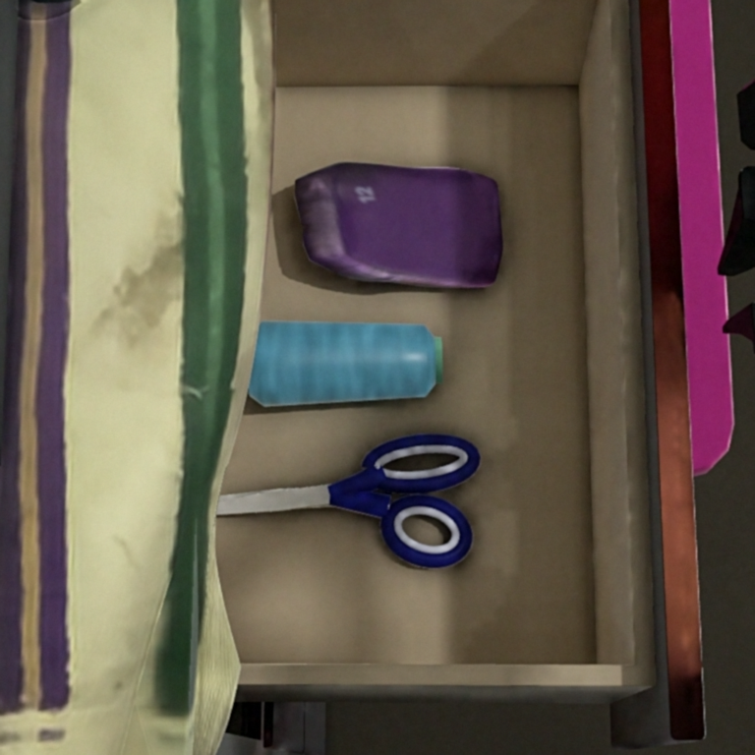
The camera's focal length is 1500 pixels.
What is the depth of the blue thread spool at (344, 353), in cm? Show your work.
Physical size ≈ 4.8 cm
Edges: (344, 322), (344, 402)
Size in pixels = 402 - 322 = 80 px
Distance from the camera = focal length · physical size / size in pixels = 1500 · 4.8 / 80 = 90.0 cm
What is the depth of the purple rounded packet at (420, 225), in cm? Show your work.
Physical size ≈ 12.7 cm
Edges: (299, 218), (502, 231)
Size in pixels = √((502 - 299)² + (231 - 218)²) = 203 px
Distance from the camera = focal length · physical size / size in pixels = 1500 · 12.7 / 203 = 93.8 cm
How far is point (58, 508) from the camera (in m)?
0.624
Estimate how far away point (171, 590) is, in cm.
63.9
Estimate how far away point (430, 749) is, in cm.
141.0
